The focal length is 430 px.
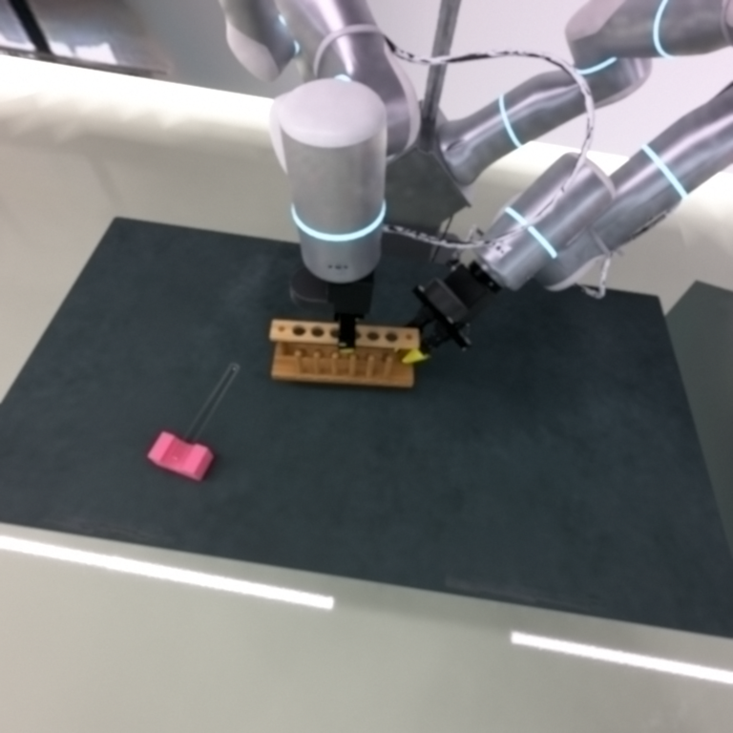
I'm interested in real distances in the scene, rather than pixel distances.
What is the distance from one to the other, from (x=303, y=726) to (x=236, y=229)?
1.84m

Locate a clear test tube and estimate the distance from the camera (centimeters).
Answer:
(208,410), 71.9 centimeters

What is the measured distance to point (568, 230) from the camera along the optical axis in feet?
2.00

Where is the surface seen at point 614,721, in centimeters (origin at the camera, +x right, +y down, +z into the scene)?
(67.4, 96.5, 118.3)

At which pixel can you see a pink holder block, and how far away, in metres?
[196, 468], 0.662 metres

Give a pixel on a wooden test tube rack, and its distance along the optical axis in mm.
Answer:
(347, 367), 755 mm

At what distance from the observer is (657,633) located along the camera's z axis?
4.250 ft

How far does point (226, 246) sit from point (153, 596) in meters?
1.02

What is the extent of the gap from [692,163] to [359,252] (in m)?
0.51

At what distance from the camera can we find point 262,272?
2.989 feet

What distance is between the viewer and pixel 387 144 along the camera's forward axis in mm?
531

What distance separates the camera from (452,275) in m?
0.69

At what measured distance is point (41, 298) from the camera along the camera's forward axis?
1735 mm

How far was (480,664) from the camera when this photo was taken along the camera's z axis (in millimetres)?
1226

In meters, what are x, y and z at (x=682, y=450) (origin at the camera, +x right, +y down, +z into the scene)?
(0.564, 0.149, 0.775)

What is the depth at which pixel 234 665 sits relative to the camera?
3.890 ft

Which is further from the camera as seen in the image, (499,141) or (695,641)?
(695,641)

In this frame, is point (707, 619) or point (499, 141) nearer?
point (707, 619)

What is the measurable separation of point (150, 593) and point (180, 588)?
0.278 feet

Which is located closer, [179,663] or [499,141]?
[499,141]
